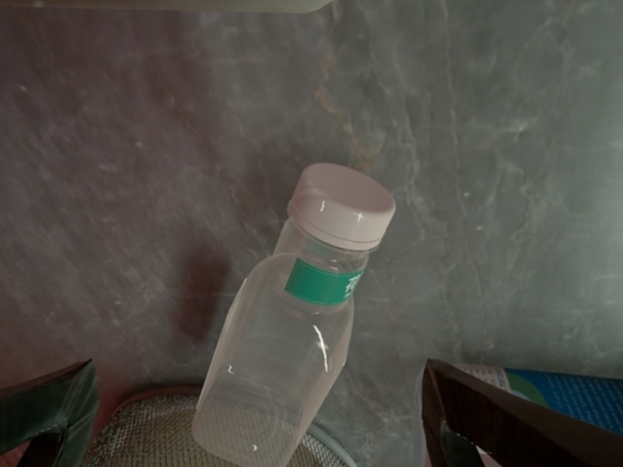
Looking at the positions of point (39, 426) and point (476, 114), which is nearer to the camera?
point (39, 426)

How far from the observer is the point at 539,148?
0.575ft

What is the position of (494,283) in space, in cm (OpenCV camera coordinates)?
(8.9, 2.4, 21.0)

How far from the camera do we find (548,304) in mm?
211

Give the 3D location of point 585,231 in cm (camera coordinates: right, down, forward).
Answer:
(12.0, -0.1, 19.0)

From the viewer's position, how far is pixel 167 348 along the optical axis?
274mm

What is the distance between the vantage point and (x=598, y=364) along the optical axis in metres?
0.224

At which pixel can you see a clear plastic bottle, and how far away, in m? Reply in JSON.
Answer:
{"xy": [293, 326], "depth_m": 0.176}

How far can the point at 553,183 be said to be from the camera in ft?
0.595

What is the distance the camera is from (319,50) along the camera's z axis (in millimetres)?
169

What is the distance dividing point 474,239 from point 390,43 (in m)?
0.097

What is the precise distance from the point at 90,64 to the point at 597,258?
0.247 metres

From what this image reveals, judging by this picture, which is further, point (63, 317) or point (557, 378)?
point (63, 317)

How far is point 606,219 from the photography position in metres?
0.186

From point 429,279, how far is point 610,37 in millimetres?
122

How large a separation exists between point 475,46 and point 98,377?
31.1cm

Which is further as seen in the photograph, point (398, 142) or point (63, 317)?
point (63, 317)

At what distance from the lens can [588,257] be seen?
0.196 m
